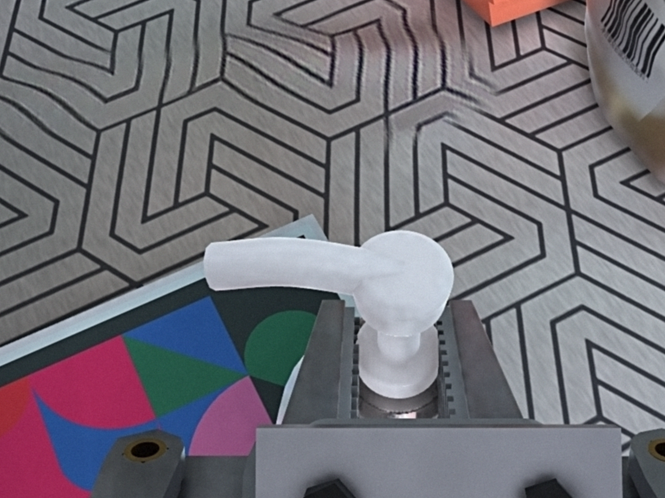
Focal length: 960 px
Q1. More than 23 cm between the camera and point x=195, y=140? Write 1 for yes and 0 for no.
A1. 1

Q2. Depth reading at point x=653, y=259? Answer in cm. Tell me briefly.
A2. Its depth is about 39 cm.

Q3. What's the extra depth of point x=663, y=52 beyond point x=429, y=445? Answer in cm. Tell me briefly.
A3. My estimate is 29 cm.

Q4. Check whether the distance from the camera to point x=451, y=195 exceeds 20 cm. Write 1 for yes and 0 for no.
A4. 1

